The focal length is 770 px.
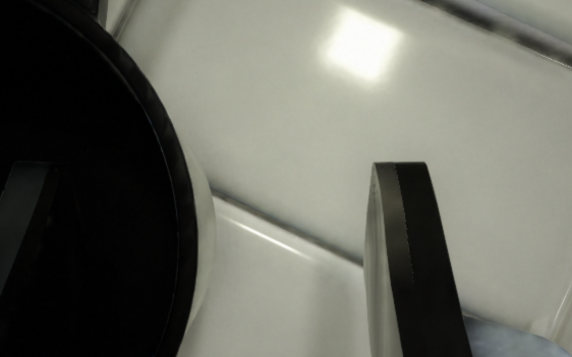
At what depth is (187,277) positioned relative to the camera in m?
0.10

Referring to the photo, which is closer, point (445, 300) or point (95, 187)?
point (445, 300)

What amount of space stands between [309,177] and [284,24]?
33 mm

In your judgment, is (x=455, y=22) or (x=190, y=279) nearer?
(x=190, y=279)

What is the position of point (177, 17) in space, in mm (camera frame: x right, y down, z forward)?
(-23, -34, 164)

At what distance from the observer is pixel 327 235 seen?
0.532 ft

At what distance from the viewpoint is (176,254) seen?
0.16 m

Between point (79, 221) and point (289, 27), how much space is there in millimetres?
74

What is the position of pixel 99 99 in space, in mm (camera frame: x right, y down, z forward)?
(-39, -17, 161)

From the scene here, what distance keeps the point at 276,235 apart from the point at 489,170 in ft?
0.15

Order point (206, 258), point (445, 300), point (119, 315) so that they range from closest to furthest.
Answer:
point (445, 300) → point (206, 258) → point (119, 315)

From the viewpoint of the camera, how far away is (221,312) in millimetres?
161

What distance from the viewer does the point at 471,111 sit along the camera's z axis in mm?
163

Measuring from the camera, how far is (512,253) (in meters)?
0.16

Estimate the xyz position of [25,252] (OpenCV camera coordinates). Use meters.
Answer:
(-0.030, 0.008, 0.087)

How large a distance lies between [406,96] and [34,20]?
78 millimetres

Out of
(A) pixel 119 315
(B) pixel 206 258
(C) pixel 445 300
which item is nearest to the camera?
(C) pixel 445 300

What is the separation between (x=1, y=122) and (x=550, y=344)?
12.2cm

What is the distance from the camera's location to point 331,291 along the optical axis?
0.529 feet

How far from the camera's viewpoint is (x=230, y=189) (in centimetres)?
16.3

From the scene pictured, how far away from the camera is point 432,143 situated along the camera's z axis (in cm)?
16.2

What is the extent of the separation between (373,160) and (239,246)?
0.03 meters

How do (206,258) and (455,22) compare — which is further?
(455,22)
